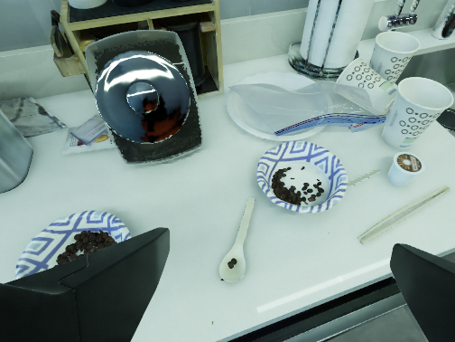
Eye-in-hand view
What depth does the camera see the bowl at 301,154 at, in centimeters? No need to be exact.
I'd say 52cm.

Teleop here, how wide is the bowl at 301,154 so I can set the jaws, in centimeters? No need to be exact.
It's about 15cm across.

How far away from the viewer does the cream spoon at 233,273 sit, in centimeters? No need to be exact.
Close to 40cm.

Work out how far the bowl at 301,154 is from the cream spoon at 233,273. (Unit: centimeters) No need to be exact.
25cm or so.

